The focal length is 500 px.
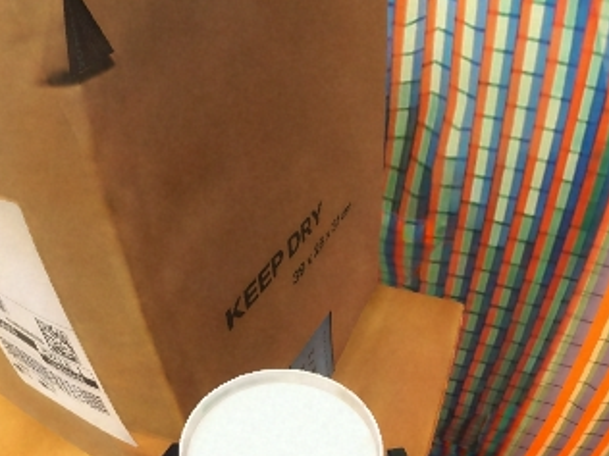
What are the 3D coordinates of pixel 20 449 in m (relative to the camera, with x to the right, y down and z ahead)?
(-0.224, 0.166, 0.318)

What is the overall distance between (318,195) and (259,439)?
0.16 meters

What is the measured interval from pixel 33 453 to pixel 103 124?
31.2 centimetres

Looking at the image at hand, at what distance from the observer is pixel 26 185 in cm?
14.3

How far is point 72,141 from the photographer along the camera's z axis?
12.7 cm

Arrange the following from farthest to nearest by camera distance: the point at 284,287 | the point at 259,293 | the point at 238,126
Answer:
the point at 284,287 > the point at 259,293 > the point at 238,126

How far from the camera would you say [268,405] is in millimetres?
156

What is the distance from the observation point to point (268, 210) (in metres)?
0.23

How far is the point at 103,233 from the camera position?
0.473ft

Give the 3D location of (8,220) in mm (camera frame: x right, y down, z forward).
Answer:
(-105, -4, 156)

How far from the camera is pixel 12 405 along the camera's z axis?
0.35 meters

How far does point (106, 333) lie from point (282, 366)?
0.14m

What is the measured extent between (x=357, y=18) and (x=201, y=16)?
0.474ft

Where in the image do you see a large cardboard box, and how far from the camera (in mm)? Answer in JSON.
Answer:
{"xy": [114, 106], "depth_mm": 130}

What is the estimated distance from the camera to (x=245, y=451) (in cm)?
14.1

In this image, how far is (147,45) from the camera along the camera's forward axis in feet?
0.44

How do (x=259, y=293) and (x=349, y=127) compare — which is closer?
(x=259, y=293)

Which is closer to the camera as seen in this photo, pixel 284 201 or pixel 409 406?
pixel 284 201
